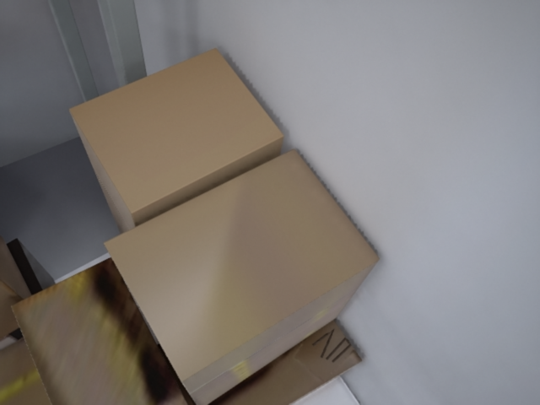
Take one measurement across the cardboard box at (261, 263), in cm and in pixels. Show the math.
True size ≈ 29.4 cm
Edge pixels: (150, 326), (346, 216)
Apparent size = √((346 - 150)² + (326 - 216)²) = 225 px
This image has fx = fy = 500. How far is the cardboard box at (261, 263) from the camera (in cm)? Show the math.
Distance = focal length × true size / apparent size = 500 × 29.4 / 225 = 65.3 cm
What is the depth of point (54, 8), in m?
1.152
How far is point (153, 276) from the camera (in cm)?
63.1
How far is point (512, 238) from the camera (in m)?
0.451
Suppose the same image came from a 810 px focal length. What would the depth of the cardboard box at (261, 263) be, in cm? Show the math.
Distance = focal length × true size / apparent size = 810 × 29.4 / 225 = 105.8 cm
